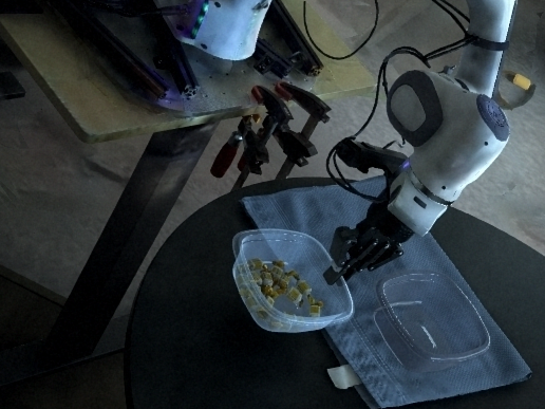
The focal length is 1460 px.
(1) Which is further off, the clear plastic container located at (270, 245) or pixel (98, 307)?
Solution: Pixel (98, 307).
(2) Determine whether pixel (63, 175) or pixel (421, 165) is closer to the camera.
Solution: Pixel (421, 165).
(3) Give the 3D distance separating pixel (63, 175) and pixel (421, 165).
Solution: 1.47 m.
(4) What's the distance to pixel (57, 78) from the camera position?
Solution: 2.26 m.
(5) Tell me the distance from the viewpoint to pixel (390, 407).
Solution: 2.10 m.
